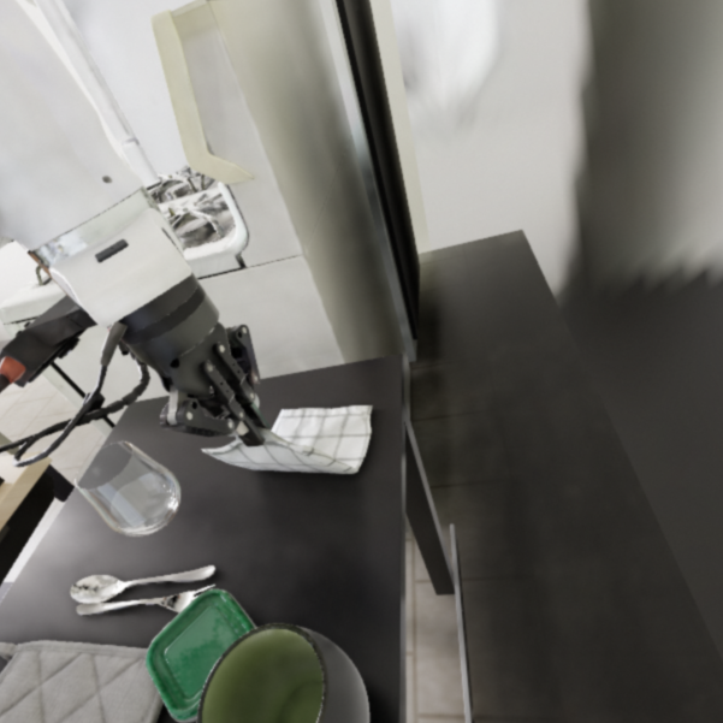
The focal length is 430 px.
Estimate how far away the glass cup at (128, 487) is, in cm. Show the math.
Physical span ≈ 11.8 cm
Edge pixels: (94, 453), (165, 524)
Span in the image = √((165 − 94)² + (524 − 453)²) = 100 px
Depth = focal length × physical span / span in the image = 430 × 11.8 / 100 = 50.7 cm
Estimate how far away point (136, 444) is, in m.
0.68
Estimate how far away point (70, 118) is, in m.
0.24
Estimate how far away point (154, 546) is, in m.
0.52
